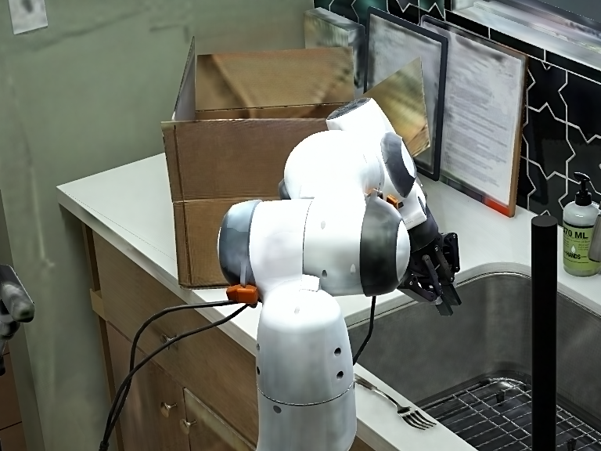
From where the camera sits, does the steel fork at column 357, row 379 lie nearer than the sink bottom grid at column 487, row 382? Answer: Yes
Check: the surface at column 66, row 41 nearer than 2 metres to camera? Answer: No
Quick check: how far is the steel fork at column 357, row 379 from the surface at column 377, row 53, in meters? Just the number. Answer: 0.93
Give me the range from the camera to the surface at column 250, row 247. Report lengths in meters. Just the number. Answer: 1.78
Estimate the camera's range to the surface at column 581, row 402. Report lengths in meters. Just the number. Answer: 2.74
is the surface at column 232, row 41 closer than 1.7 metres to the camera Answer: No
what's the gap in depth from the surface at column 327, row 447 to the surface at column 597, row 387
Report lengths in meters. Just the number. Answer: 0.92
